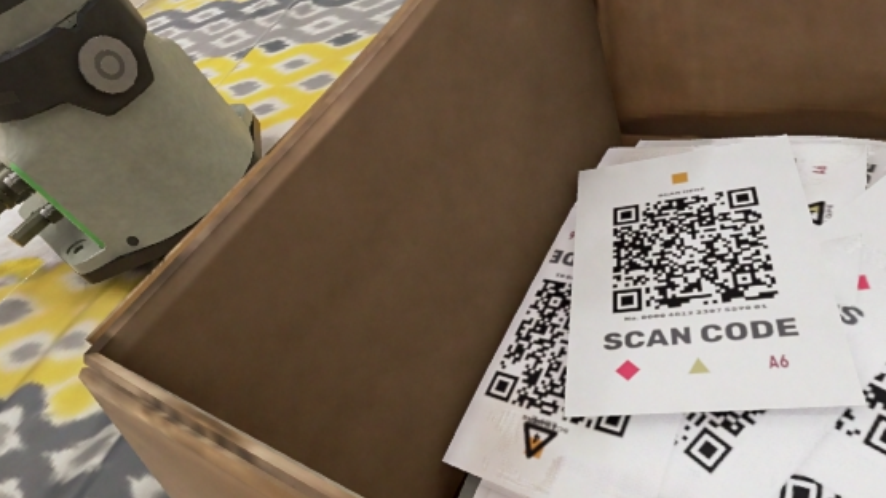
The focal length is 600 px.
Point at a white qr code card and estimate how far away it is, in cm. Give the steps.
Position in the image: (747, 284)
Opposite edges: (573, 280), (826, 270)
Apparent span = √((826 − 573)² + (280 − 270)²) = 253 px
Actual span ≈ 10.4 cm
Depth = focal length × actual span ÷ apparent span = 600 × 10.4 ÷ 253 = 24.7 cm
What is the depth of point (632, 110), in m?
0.354
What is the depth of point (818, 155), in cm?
29.0
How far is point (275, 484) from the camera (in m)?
0.104
